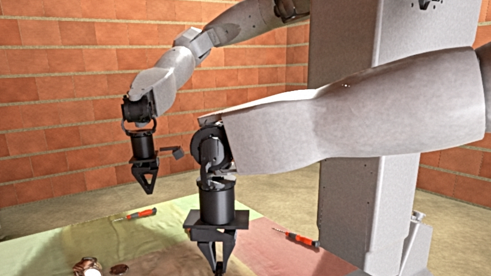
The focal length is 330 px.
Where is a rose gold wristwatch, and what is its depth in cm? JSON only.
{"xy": [90, 273], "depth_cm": 64.0}
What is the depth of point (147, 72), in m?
0.894
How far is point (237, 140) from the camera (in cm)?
44.2
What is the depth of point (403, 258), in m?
1.011
